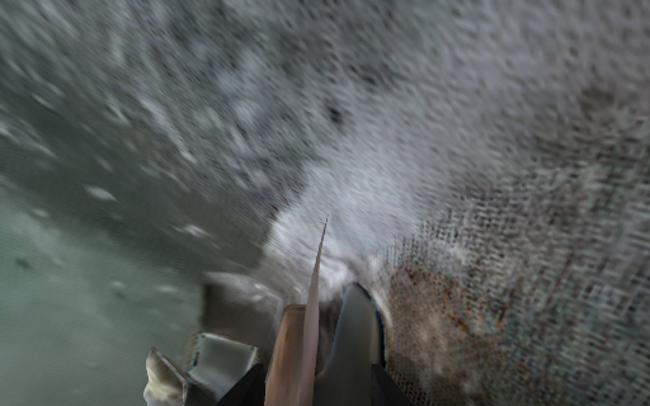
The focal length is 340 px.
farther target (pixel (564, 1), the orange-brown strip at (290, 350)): the orange-brown strip at (290, 350)
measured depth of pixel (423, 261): 113 mm
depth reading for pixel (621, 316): 72 mm
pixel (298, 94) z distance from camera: 80 mm
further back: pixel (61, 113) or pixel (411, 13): pixel (61, 113)
